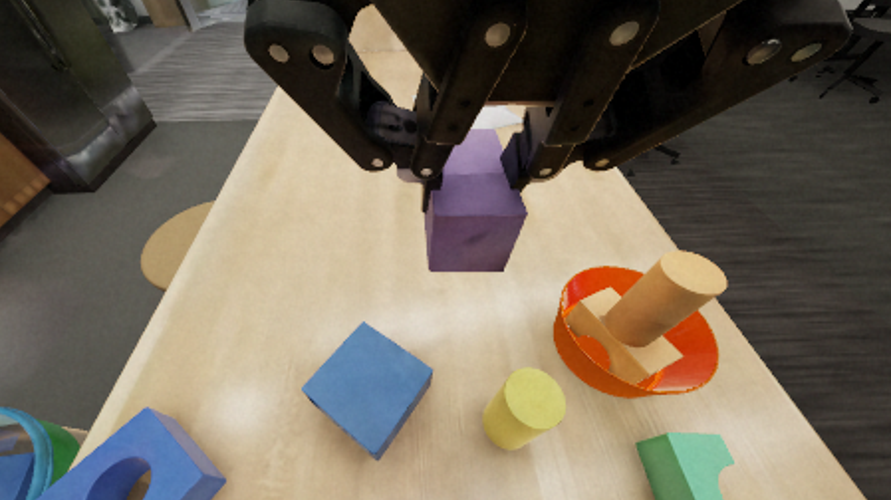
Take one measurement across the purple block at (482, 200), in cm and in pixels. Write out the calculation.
Actual size ≈ 4.0 cm
Opposite edges: (429, 200), (523, 200)
Apparent size = 523 - 429 = 94 px
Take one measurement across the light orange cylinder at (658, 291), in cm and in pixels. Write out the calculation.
Actual size ≈ 4.0 cm
Opposite edges: (645, 274), (680, 322)
Apparent size = √((680 - 645)² + (322 - 274)²) = 59 px
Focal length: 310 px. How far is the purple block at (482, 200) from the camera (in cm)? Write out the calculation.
Distance from the camera = focal length · actual size / apparent size = 310 · 4.0 / 94 = 13.2 cm
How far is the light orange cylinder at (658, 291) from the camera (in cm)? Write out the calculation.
Distance from the camera = focal length · actual size / apparent size = 310 · 4.0 / 59 = 21.0 cm
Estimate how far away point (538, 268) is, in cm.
36.1
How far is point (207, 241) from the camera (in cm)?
39.2
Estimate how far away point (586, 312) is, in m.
0.283
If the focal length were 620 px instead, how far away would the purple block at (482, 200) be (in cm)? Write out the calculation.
Distance from the camera = focal length · actual size / apparent size = 620 · 4.0 / 94 = 26.4 cm
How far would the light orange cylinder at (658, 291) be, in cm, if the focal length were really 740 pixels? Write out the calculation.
Distance from the camera = focal length · actual size / apparent size = 740 · 4.0 / 59 = 50.2 cm
